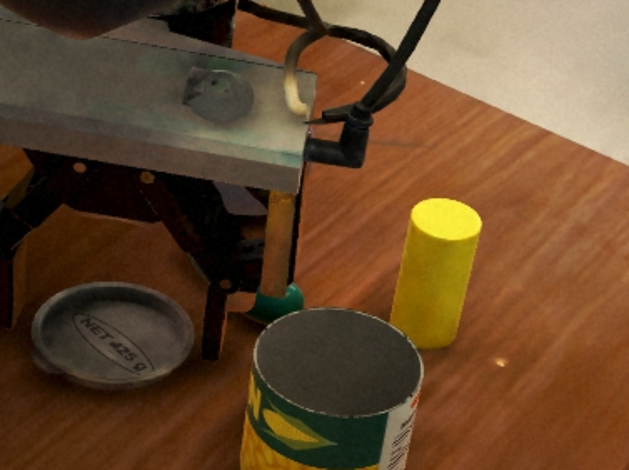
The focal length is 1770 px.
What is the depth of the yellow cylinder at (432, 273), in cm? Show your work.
True size ≈ 3.0 cm
Edge pixels: (400, 266), (468, 281)
Size in the image = √((468 - 400)² + (281 - 266)²) = 70 px
Distance = focal length × true size / size in the image = 1770 × 3.0 / 70 = 75.9 cm
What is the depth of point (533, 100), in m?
2.47
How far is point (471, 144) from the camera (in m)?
0.91
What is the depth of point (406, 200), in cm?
85.5
